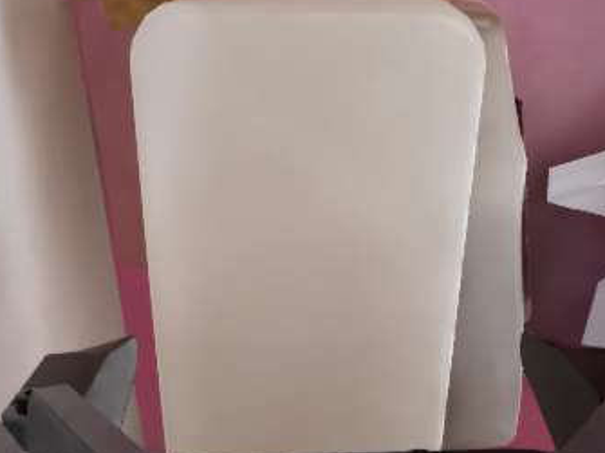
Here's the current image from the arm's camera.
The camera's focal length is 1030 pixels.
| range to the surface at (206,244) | 24.9 cm |
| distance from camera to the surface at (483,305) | 29.2 cm |
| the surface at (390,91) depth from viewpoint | 23.6 cm |
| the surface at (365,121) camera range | 23.8 cm |
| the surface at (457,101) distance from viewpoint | 23.6 cm |
